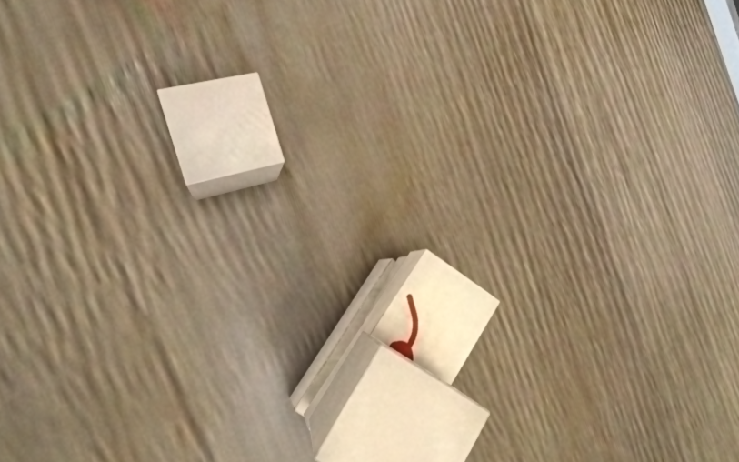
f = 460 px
real distance point (94,65) to the off-white block near (401,417) = 15.0 centimeters
depth to the off-white block near (401,417) = 10.1 centimeters
closer one (point (189,332), point (175,105)) = point (175,105)
point (309,230) z-depth = 17.4 centimeters
depth of point (714,445) = 21.9 centimeters
